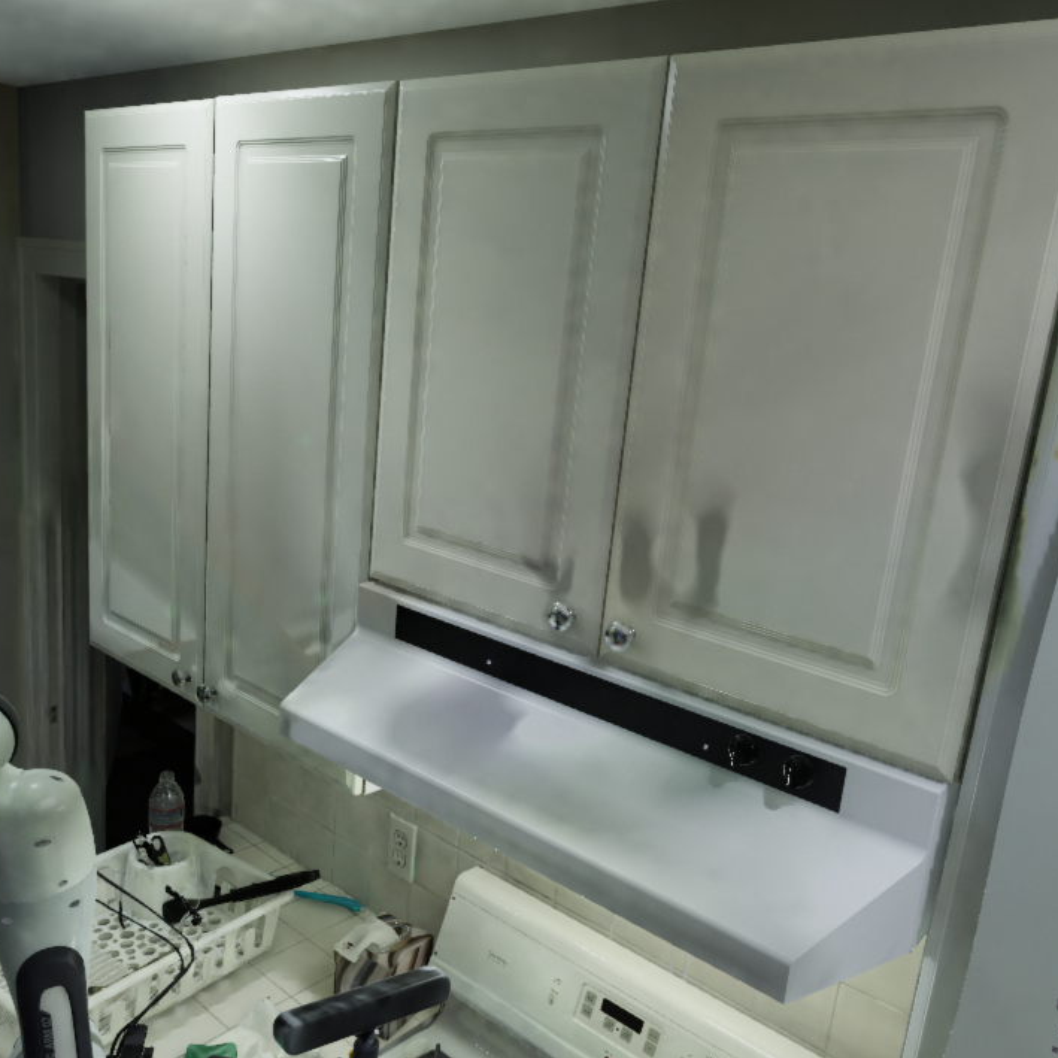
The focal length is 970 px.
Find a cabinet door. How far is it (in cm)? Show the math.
Pixel: (852, 381)
Edges: (750, 711), (896, 34)
Apparent size = sqrt((896 - 750)^2 + (711 - 34)^2) = 693 px
Physical size: about 59.0 cm
Distance = focal length * physical size / apparent size = 970 * 59.0 / 693 = 82.6 cm
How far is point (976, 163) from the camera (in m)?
0.750
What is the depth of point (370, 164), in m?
1.157
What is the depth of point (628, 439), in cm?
97.9
